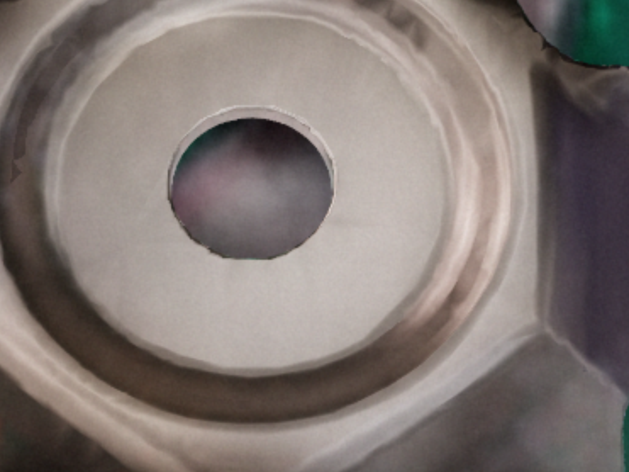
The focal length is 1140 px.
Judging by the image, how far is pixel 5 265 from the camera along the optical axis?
0.098 m

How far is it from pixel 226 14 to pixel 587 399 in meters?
0.050

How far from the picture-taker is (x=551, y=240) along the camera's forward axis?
102 mm

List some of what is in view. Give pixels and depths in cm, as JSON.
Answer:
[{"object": "hexagonal metal plate", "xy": [551, 264], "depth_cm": 10.1}]

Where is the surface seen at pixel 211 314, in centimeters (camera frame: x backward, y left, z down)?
(-10.1, 0.9, 0.7)

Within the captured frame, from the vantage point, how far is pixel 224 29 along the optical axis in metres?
0.112

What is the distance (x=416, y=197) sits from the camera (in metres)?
0.106

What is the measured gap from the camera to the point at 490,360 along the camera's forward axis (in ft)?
0.319

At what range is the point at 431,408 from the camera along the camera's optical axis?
9.6cm

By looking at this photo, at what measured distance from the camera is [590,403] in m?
0.102

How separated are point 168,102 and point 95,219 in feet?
0.045

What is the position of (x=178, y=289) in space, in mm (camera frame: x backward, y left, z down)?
(-102, 12, 5)

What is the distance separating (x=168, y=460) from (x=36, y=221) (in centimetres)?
2.6

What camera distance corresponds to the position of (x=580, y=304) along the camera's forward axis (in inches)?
4.02

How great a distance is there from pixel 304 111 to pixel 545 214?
25 millimetres
